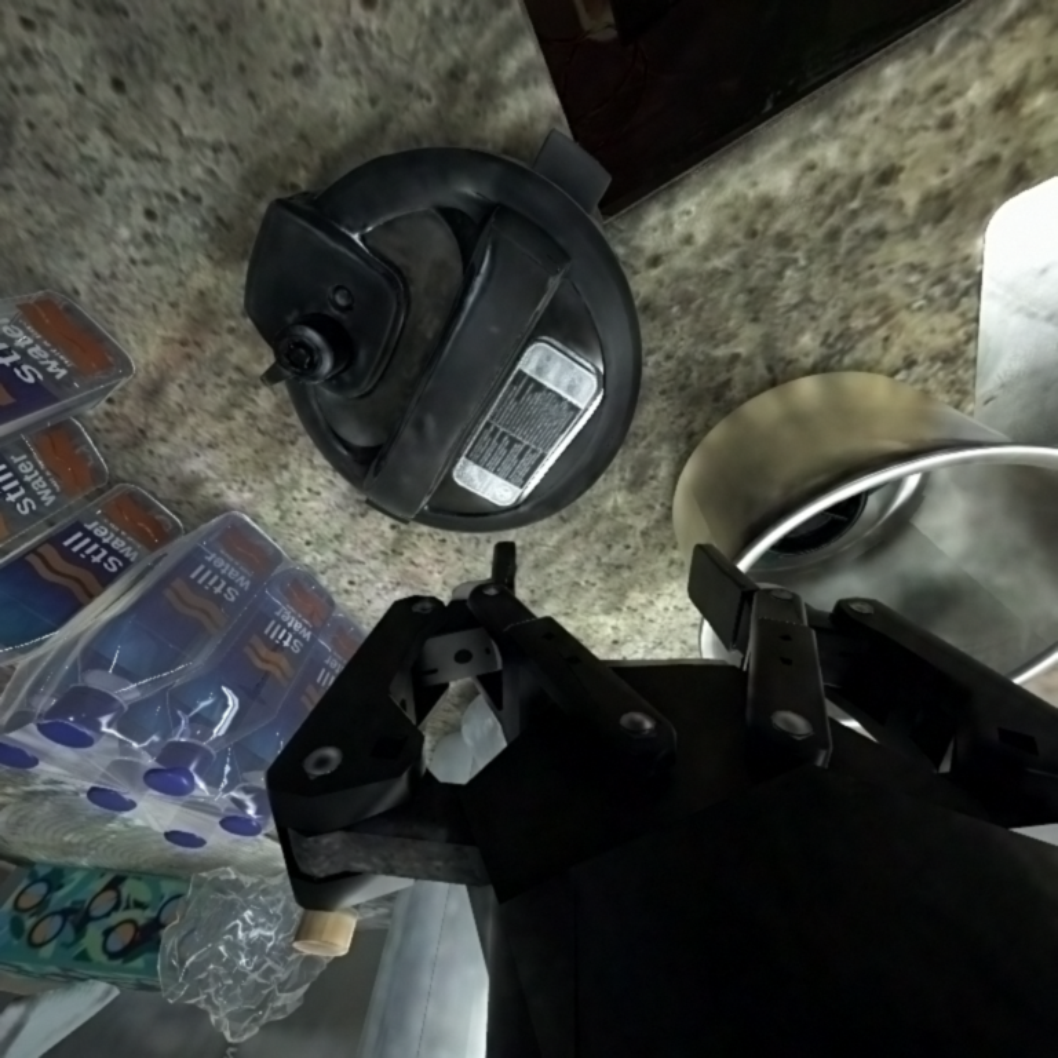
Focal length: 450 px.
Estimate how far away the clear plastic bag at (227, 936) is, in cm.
47.6
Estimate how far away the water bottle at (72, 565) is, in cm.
30.0
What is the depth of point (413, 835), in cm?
6.7
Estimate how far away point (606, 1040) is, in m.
0.03
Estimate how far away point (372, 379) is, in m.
0.25
